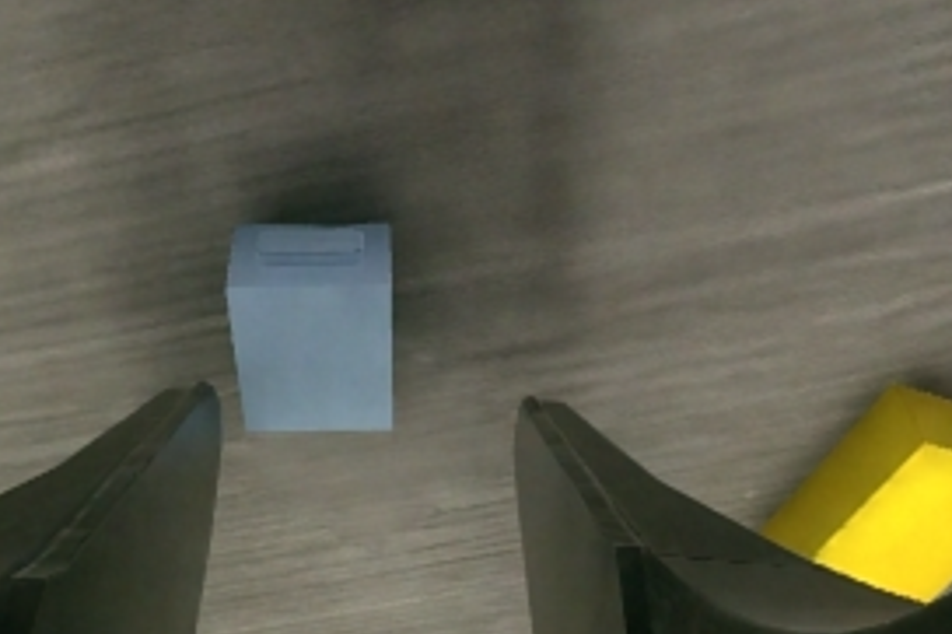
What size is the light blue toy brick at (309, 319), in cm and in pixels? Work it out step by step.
Actual span ≈ 2.8 cm
Endpoints: (309, 225), (309, 430)
Span in pixels = 430 - 225 = 205 px
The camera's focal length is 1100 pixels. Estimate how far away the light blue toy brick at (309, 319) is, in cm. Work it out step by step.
Distance = focal length × actual span / span in pixels = 1100 × 2.8 / 205 = 15.0 cm
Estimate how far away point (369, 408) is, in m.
0.148
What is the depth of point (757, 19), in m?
0.127
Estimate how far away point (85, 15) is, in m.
0.125
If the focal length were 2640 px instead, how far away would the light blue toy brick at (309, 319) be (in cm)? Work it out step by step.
Distance = focal length × actual span / span in pixels = 2640 × 2.8 / 205 = 36.1 cm
